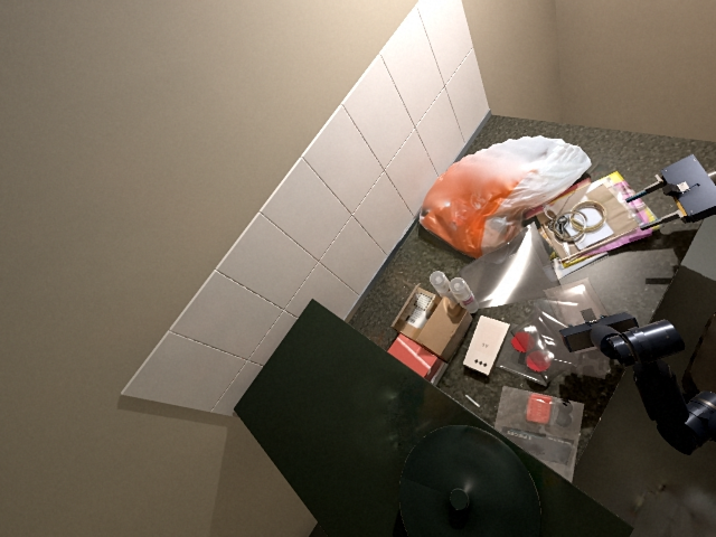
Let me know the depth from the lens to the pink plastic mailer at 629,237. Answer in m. Approximately 1.12 m.
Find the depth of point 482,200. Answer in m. Approximately 1.27 m.
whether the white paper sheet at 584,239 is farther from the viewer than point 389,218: No.
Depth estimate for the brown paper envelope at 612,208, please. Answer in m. Approximately 1.17 m.
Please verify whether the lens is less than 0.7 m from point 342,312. No.
